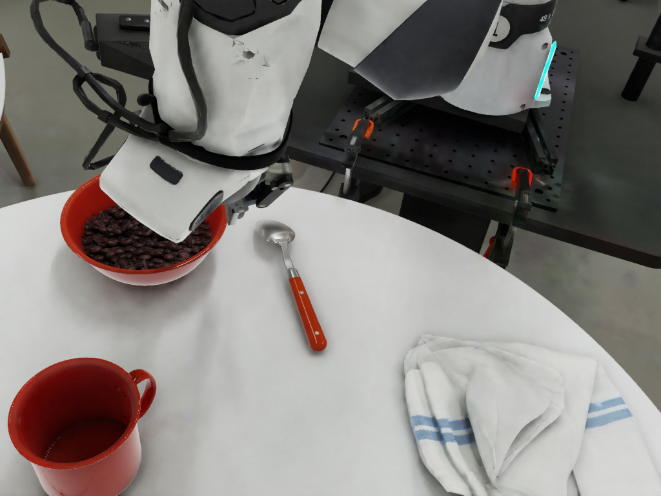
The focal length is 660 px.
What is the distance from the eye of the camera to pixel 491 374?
61.1 cm

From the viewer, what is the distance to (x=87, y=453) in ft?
1.791

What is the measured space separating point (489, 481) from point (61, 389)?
357 millimetres

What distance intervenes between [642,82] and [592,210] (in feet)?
1.039

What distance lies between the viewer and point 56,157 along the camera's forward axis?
194.8 cm

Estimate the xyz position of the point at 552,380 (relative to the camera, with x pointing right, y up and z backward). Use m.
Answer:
(0.207, -0.124, -0.619)

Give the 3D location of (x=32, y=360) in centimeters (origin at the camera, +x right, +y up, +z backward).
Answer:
(-27.1, -10.2, -60.4)

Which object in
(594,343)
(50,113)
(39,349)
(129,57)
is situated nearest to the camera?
(129,57)

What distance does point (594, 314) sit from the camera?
174.8cm

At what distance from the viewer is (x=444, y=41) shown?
0.364 metres

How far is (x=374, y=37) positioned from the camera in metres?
0.376

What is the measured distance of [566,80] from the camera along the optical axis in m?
1.035

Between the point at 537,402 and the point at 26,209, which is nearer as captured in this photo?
the point at 537,402

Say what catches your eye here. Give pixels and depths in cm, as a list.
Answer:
- red cup (100,447): 55.1 cm
- spoon (283,234): 72.2 cm

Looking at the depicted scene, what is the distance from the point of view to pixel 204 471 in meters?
0.549

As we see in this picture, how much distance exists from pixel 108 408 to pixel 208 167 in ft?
0.851

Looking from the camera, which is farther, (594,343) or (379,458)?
(594,343)

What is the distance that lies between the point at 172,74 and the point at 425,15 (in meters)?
0.139
